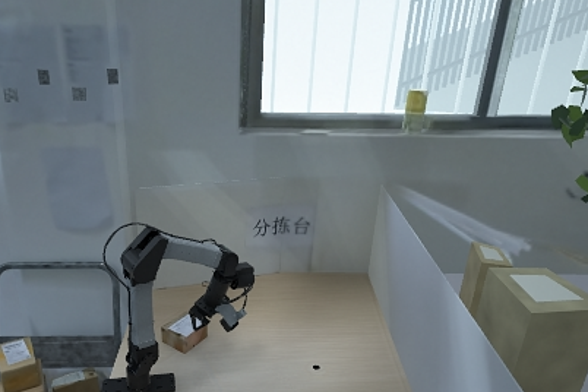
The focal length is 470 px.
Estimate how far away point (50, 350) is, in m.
1.808
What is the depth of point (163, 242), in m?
1.138
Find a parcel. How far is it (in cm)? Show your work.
Location: (22, 362)
Edge pixels: (11, 340), (22, 390)
Size in pixels = sqrt((22 - 11)^2 + (390 - 340)^2) = 51 px
Real size ≈ 18.3 cm
Depth = focal length * real size / size in pixels = 470 * 18.3 / 51 = 168.6 cm
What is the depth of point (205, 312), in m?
1.343
